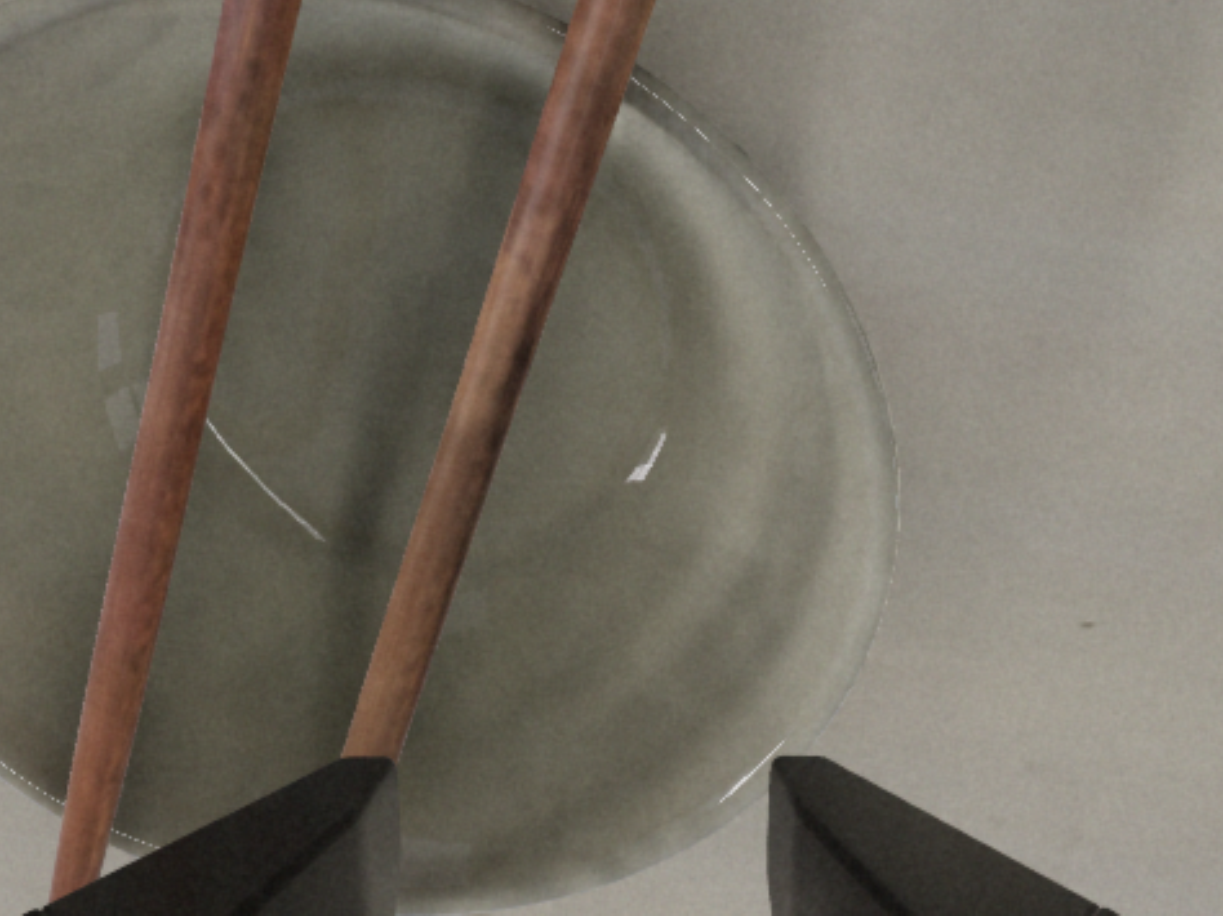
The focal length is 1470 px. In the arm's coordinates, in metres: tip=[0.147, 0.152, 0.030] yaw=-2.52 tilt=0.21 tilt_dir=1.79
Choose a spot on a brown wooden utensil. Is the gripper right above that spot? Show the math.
Brown wooden utensil: at (158, 509)
Where the gripper would land: (656, 253)
Gap right in the image ≈ -0.050 m
Gap up in the image ≈ -0.007 m
Image right, in the arm's axes = (cos(yaw), sin(yaw)) = (cos(-2.52), sin(-2.52)) = (-0.813, -0.582)
Image up, in the arm's axes = (-sin(yaw), cos(yaw)) = (0.582, -0.813)
Move = gap right × image right + gap up × image up = -0.050 × (-0.813, -0.582) + (-0.007) × (0.582, -0.813) = (0.037, 0.035) m
Target = tip + move = (0.147, 0.152) + (0.037, 0.035) = (0.184, 0.187) m
Length of the move = √(0.037² + 0.035²) = 0.051 m
Lined up (within 0.02 m)? 0.051 ≥ 0.02, so no
